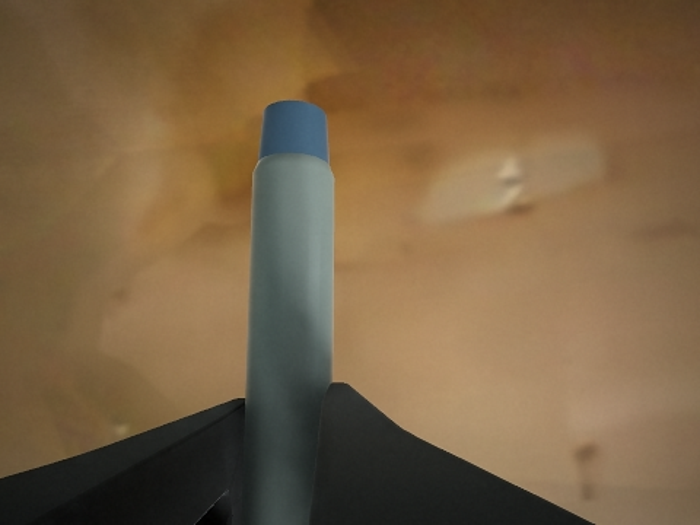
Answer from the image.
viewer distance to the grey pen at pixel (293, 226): 6 centimeters
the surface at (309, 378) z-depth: 6 centimeters
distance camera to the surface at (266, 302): 6 centimeters
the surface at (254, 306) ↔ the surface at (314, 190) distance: 2 centimeters
